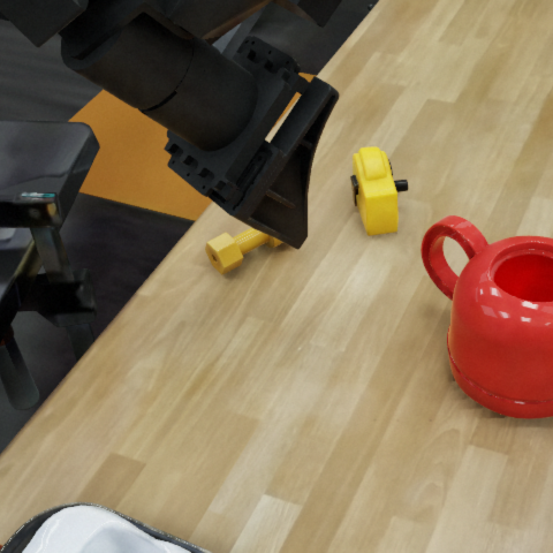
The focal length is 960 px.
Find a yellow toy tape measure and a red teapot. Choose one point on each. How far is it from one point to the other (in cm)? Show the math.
Yellow toy tape measure: pixel (366, 179), depth ≈ 76.9 cm
Red teapot: pixel (521, 339), depth ≈ 59.4 cm
Difference in the image plane ≈ 14.9 cm
Depth difference = 76.9 - 59.4 = 17.5 cm
Straight-line distance = √(difference in the image plane² + depth difference²) = √(14.9² + 17.5²) = 23.0 cm
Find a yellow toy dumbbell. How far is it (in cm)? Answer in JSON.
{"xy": [226, 248], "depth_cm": 74.1}
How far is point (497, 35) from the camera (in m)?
1.02
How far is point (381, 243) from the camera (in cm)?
77.5
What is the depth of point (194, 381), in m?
0.67
